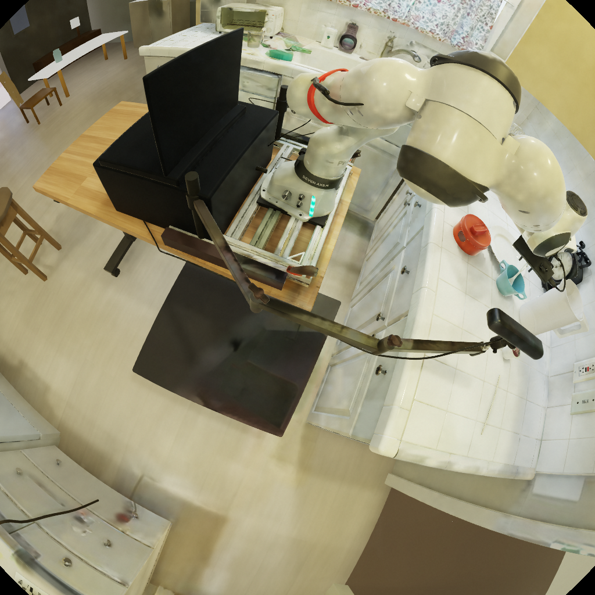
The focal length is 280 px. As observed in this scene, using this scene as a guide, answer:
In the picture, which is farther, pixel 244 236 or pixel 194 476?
pixel 194 476

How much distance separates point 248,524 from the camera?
1.091m

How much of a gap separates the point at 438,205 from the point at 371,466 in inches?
53.39

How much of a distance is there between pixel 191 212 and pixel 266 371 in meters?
0.712

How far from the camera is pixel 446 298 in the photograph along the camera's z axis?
26.05 inches

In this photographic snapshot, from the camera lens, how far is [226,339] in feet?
3.624

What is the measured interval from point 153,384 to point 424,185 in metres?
1.479

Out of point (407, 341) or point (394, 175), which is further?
point (394, 175)

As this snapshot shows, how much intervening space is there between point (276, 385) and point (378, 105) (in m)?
1.014

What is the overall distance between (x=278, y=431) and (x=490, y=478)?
0.860 metres

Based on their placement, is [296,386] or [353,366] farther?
[296,386]

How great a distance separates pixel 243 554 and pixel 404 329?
146.4 centimetres

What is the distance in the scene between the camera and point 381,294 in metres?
1.027

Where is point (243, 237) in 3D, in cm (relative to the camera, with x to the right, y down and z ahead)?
(-15.2, -16.6, 74.9)

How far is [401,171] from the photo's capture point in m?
0.284

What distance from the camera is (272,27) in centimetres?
107.6

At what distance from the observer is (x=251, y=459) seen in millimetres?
1235

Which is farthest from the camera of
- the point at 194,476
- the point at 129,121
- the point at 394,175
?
the point at 394,175

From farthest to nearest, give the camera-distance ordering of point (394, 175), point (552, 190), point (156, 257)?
point (156, 257) > point (394, 175) > point (552, 190)

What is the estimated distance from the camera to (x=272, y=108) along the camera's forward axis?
1267 mm

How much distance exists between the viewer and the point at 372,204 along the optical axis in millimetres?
1666

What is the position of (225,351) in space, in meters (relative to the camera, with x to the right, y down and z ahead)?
(-0.293, 0.219, 1.087)

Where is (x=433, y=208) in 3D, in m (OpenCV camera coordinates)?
(0.439, -0.287, 0.788)
